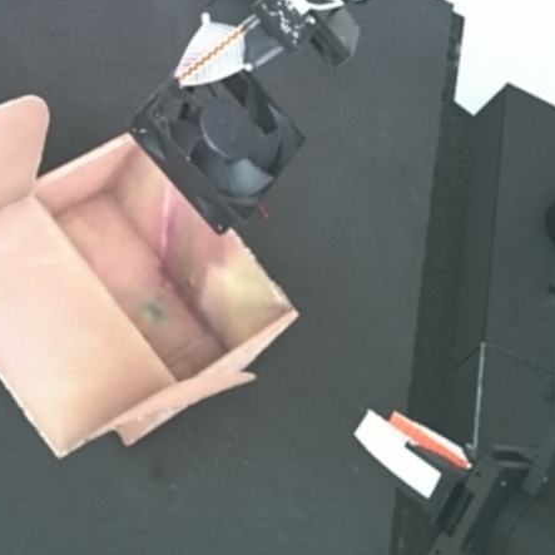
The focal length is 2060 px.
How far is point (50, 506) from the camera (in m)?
1.358
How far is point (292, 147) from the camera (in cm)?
130.9
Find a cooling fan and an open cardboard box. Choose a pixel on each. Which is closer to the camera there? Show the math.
Cooling fan: pixel (189, 158), depth ≈ 127.4 cm
Open cardboard box: pixel (119, 259), depth ≈ 148.8 cm
Depths: 127.4 < 148.8
Answer: cooling fan
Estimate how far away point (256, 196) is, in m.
1.280
